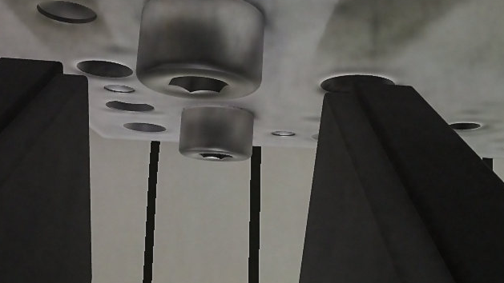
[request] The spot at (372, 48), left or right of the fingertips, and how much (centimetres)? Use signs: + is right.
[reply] 2.1
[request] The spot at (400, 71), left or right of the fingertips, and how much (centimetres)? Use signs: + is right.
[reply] 2.6
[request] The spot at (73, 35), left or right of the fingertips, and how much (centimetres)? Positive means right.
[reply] -1.6
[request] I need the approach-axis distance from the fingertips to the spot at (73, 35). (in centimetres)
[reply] 1.2
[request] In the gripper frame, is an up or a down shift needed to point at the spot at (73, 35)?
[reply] up
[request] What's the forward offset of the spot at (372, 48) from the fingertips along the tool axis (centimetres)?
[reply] 1.1
